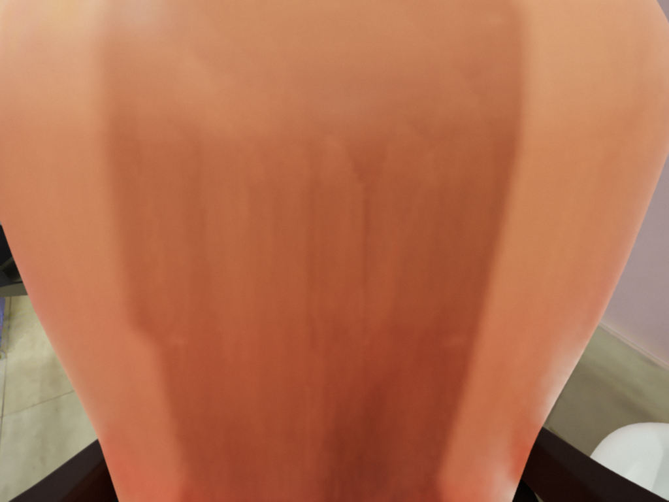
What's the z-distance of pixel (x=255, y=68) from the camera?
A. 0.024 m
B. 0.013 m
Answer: A
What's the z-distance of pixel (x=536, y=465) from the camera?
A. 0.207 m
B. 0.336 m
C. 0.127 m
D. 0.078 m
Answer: D
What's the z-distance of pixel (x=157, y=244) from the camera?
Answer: 0.029 m
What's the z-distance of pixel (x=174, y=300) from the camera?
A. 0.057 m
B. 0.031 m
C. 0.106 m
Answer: B
